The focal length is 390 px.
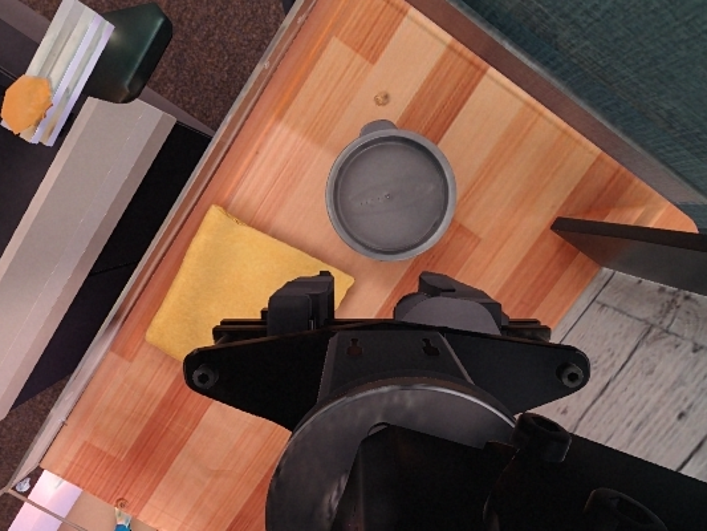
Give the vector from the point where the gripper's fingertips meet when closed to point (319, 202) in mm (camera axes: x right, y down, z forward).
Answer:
(-31, -56, 92)

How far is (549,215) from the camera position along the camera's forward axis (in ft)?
0.839

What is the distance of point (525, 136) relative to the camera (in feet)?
0.812

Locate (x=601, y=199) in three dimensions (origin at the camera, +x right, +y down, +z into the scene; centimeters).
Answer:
(16.1, -4.3, 25.4)

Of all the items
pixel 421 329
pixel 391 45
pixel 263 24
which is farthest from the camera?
pixel 263 24

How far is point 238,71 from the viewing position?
73.4 cm

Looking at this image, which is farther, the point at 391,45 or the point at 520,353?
the point at 391,45

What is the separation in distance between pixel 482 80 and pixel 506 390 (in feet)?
0.684

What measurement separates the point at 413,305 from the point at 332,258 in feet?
0.518

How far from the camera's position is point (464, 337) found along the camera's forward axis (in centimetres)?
9.6

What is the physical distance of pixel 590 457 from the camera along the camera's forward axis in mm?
40

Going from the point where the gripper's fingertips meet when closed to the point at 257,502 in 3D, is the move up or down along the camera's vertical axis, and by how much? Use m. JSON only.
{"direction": "down", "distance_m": 0.157}

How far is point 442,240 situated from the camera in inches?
10.14

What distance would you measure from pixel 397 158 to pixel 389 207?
0.025 m

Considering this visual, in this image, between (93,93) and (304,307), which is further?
(93,93)

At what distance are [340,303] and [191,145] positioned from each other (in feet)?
1.037

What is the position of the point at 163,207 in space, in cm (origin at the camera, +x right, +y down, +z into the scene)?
(-23.8, -7.2, 49.7)

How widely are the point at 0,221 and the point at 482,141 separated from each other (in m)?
0.349

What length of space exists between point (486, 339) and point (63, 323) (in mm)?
494

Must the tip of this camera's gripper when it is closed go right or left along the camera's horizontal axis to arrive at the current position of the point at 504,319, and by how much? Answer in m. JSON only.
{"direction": "right", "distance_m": 0.036}

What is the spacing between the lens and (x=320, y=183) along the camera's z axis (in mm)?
251

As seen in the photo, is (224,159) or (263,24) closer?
(224,159)

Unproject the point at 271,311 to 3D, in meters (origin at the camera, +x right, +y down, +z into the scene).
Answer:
(-0.023, 0.013, 0.110)

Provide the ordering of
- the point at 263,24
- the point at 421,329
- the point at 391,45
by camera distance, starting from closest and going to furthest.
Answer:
the point at 421,329
the point at 391,45
the point at 263,24

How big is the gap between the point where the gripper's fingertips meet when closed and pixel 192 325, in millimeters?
146

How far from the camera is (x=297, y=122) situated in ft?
0.803

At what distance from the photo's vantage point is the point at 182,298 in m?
0.246
